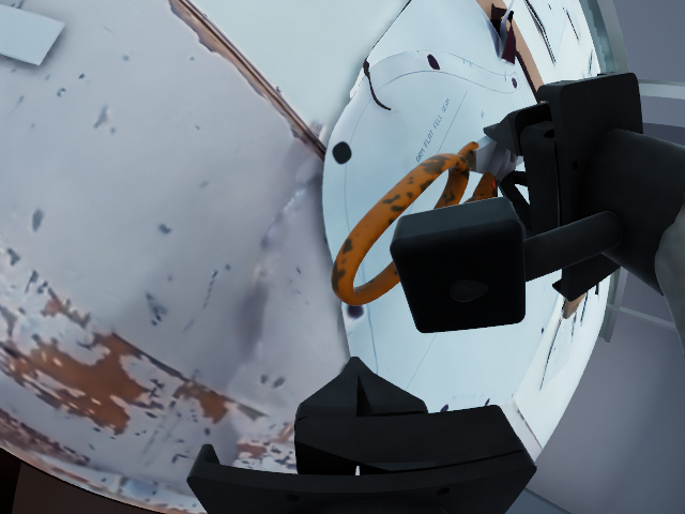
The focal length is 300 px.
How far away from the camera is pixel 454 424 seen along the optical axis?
0.08 meters

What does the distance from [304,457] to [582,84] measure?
0.16 metres

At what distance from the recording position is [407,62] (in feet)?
0.64

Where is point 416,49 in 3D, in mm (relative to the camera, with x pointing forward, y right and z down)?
(199, 60, -167)

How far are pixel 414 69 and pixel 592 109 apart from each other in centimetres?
15.9

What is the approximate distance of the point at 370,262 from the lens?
21.5cm

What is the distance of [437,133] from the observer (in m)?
0.23

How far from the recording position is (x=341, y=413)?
8.7 centimetres

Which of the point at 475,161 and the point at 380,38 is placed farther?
the point at 380,38

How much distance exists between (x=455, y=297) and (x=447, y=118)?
0.20 m

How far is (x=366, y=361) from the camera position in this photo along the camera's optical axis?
23.6 cm

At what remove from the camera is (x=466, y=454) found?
6.9cm

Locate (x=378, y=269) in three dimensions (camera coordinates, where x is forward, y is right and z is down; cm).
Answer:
(22.1, 2.6, 0.9)

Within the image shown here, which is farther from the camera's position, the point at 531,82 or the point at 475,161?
the point at 531,82

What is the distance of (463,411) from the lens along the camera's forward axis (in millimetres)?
84

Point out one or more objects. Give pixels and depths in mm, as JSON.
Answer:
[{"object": "orange handled scissors", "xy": [470, 155], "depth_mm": 150}]

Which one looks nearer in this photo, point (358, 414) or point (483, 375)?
point (358, 414)

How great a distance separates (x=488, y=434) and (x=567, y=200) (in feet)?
0.30
